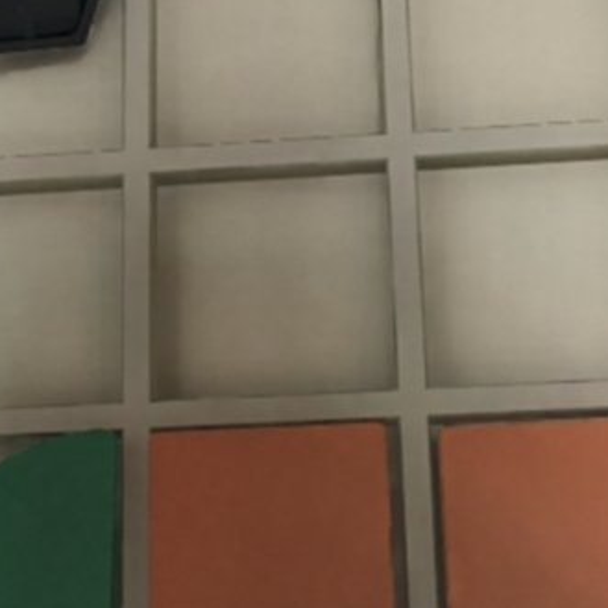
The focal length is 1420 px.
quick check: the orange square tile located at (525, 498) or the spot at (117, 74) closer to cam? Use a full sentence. Looking at the orange square tile located at (525, 498) and the spot at (117, 74), the camera sits closer to the orange square tile located at (525, 498).
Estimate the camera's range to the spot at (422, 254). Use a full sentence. Looking through the camera, the spot at (422, 254) is about 15.9 cm away.
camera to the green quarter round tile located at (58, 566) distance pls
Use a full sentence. The green quarter round tile located at (58, 566) lies at roughly 14.5 cm from the camera.
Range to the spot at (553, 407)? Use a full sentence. Seen from the camera, the spot at (553, 407) lies at a depth of 14.9 cm.
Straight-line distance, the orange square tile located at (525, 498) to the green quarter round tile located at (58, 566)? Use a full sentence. The direct distance between the orange square tile located at (525, 498) and the green quarter round tile located at (58, 566) works out to 4.9 cm.
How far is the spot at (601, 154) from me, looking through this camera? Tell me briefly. The depth of the spot at (601, 154) is 16.0 cm.
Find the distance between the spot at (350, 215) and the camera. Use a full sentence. The distance from the camera to the spot at (350, 215) comes out to 16.1 cm.
